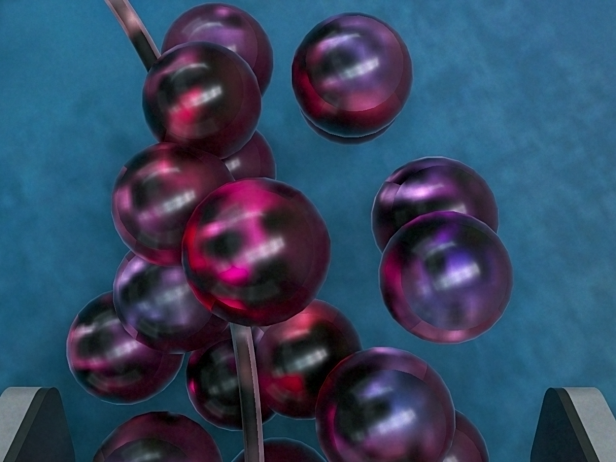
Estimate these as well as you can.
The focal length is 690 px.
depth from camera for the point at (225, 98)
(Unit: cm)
10

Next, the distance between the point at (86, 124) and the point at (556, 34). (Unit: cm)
12

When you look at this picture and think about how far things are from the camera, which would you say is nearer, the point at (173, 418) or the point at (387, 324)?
point at (173, 418)

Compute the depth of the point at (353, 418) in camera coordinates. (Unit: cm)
9

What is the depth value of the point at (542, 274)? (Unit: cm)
18

